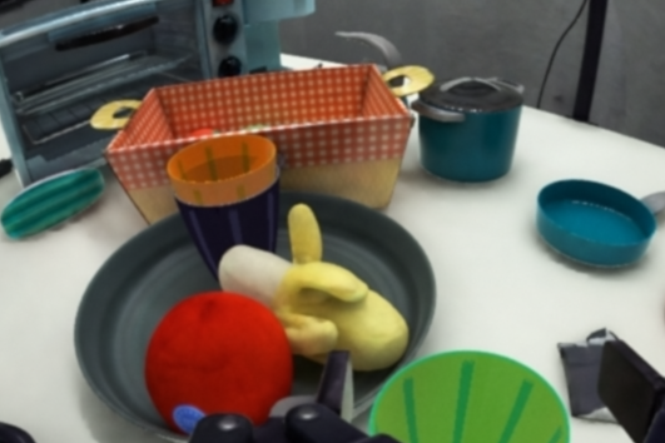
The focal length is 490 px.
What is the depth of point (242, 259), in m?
0.286
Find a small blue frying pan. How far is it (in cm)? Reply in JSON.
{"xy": [581, 232], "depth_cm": 42.2}
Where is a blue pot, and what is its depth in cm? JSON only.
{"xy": [496, 134], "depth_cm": 46.9}
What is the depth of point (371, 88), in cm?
52.5
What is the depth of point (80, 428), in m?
0.251
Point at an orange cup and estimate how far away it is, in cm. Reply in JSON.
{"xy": [253, 155], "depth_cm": 36.0}
